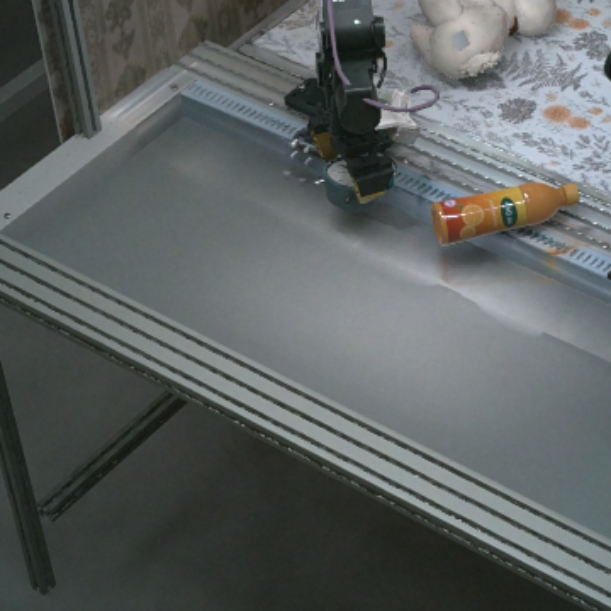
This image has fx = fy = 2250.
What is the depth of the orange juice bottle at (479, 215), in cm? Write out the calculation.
True span ≈ 19.1 cm
Endpoints: (433, 225), (566, 197)
Span in the image = sqrt((566 - 433)^2 + (225 - 197)^2) = 136 px
Distance = focal length * true span / span in the image = 2250 * 19.1 / 136 = 316.0 cm
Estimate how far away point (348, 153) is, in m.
3.112
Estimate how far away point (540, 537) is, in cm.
274.0
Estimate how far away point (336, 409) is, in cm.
291.5
